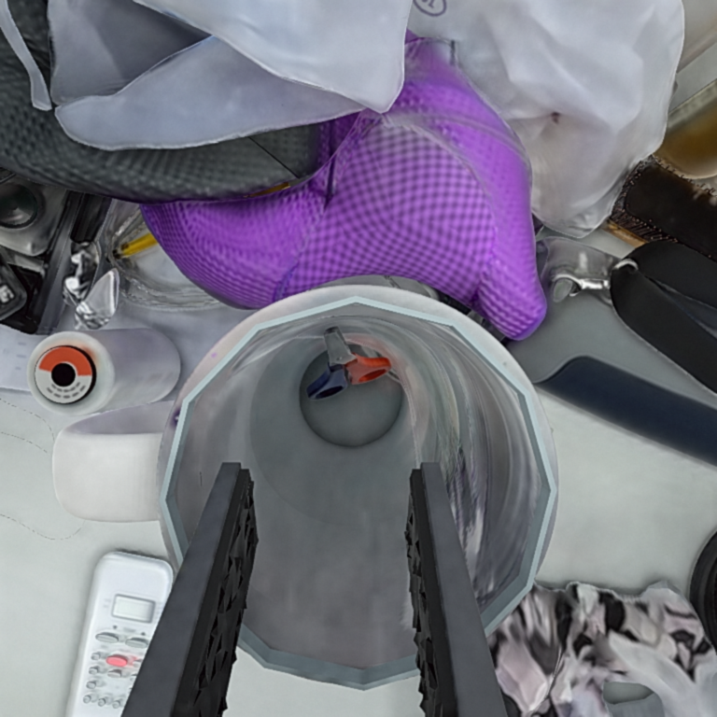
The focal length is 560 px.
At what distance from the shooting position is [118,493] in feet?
0.507

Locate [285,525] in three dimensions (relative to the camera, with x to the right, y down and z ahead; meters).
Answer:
(-0.029, 0.066, 0.223)

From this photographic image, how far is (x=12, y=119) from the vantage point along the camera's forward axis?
0.279m

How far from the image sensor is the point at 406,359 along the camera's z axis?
0.315 metres

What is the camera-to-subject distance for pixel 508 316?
0.279 metres

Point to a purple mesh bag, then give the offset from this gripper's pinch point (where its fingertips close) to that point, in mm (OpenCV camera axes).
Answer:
(466,223), offset (57, -96, 134)

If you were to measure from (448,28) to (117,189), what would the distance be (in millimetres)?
188

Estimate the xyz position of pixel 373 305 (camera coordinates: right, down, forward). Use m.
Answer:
(0.004, -0.012, 0.132)

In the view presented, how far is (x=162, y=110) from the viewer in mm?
238

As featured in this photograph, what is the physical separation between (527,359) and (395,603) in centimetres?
17.6

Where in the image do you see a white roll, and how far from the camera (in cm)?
[89,383], 27.3 cm

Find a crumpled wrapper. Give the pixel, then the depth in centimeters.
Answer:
(76,288), 33.7 centimeters

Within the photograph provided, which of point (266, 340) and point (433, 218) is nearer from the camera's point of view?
point (266, 340)

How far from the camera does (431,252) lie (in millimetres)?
272

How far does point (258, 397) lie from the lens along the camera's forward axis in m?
0.259

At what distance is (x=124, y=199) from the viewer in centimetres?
28.9

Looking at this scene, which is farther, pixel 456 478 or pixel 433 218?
pixel 433 218

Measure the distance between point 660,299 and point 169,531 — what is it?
0.259 m

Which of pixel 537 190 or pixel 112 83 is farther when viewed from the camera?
pixel 537 190

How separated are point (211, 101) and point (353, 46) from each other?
0.087 m

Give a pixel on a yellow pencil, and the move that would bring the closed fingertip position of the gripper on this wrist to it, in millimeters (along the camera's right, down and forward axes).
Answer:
(150, 240), offset (-132, -112, 245)
